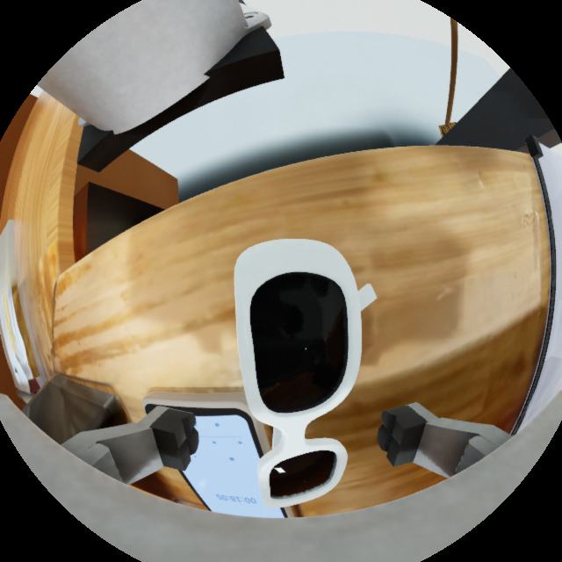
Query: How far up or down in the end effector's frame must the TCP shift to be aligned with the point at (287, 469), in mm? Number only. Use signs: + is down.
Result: +33
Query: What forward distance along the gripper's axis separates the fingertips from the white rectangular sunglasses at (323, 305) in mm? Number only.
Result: 9
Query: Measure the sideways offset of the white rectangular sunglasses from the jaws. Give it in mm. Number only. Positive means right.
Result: +13
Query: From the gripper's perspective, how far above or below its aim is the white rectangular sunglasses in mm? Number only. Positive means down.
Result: -48
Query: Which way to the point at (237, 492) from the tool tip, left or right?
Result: left
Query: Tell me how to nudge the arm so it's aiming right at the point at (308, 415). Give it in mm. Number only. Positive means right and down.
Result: (+8, -3)
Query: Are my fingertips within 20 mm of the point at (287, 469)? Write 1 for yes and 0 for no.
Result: 0
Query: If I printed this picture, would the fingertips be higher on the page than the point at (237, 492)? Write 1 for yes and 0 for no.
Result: 1
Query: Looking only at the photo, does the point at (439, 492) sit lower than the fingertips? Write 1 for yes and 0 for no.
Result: 1
